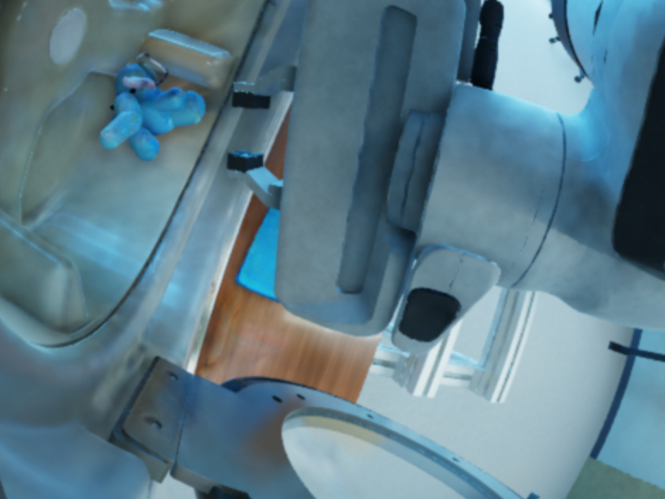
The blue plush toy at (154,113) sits 7.1 inches from the camera.
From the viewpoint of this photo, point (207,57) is 7.1 inches away.
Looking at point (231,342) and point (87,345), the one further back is point (231,342).
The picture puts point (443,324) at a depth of 5.4 inches.
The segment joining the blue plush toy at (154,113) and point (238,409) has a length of 7.5 inches.
